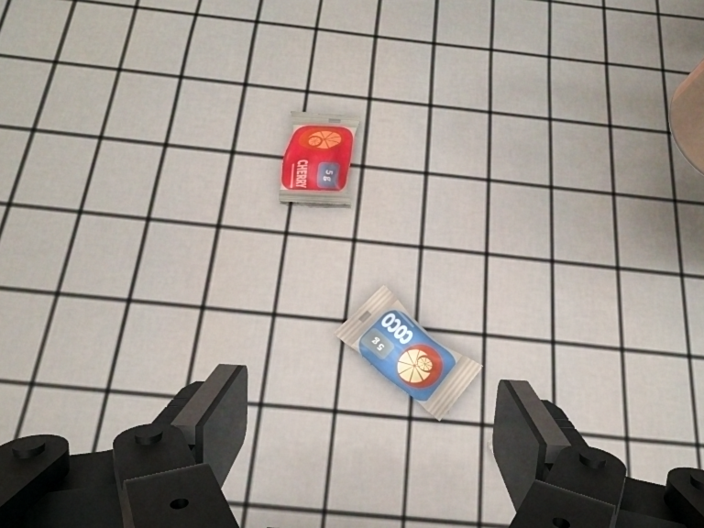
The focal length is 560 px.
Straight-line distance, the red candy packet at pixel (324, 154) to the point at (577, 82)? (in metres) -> approx. 0.172 metres
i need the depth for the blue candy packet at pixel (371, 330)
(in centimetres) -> approx. 29.5 centimetres
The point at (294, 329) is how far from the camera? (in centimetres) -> approx. 30.0 centimetres
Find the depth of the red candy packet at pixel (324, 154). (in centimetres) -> approx. 32.4 centimetres
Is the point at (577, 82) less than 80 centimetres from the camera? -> yes
